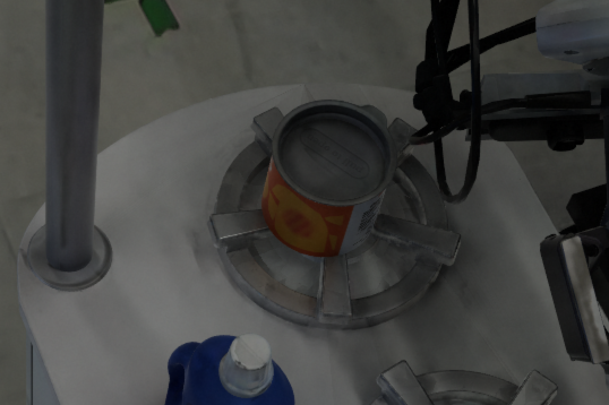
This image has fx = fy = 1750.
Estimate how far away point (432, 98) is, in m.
0.88
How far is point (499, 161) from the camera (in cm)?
102.6
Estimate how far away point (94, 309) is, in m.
0.93
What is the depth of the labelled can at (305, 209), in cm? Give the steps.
True span ~ 6.2 cm
Endpoints: (261, 197), (371, 229)
Apparent span = sqrt((371 - 261)**2 + (229 - 197)**2) = 115 px
Distance from the camera = focal length * true span / apparent span = 1750 * 6.2 / 115 = 94.3 cm
